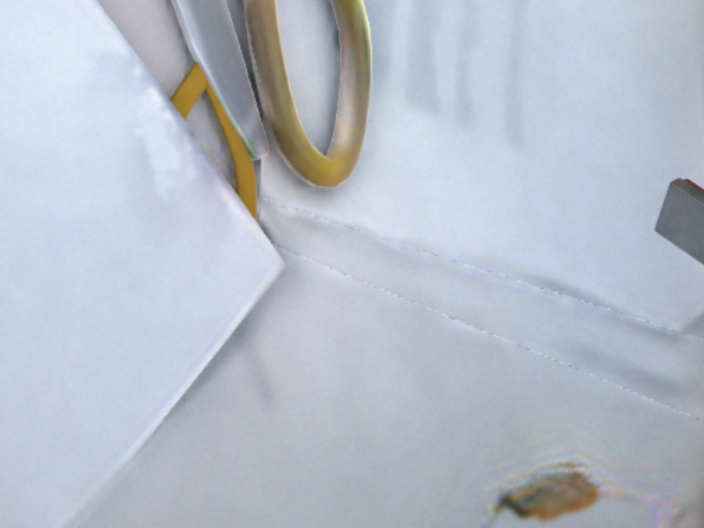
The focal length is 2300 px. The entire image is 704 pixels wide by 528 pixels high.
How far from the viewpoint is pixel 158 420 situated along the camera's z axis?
28.05 inches

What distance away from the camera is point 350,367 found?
0.769 m

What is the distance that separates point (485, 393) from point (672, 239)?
0.482 ft

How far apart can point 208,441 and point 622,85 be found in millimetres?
252

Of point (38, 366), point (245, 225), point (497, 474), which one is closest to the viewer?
point (38, 366)

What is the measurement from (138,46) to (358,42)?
0.084 meters

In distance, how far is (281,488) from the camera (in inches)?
29.05

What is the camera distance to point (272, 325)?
0.754 metres

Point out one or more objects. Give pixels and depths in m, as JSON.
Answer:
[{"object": "gold handled scissors", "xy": [290, 145], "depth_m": 0.764}]

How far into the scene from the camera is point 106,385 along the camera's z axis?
2.312 feet

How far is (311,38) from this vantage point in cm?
79.5

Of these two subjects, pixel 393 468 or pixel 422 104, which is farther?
pixel 422 104

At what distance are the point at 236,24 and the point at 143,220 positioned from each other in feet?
0.297

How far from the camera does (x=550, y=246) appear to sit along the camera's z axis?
0.838 m

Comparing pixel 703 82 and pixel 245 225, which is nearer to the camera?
pixel 245 225

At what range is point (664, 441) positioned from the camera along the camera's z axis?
0.850m

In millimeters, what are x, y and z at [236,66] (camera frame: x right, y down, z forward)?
(-38, -66, 767)

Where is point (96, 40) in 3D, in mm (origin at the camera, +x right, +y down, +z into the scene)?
(-81, -71, 732)
